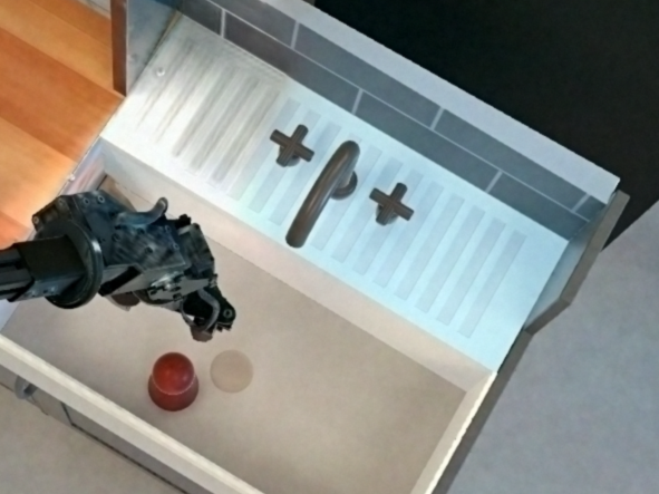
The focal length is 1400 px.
Judging by eye, the spot at pixel x=603, y=231 is 94.5 centimeters from the camera.
Judging by eye, the spot at pixel x=80, y=277 is 74.8 centimeters from the camera.
Judging by eye, the spot at pixel x=341, y=60 is 98.2 centimeters from the camera.
Judging by eye, the spot at pixel x=467, y=424 is 100.2 centimeters from the camera.
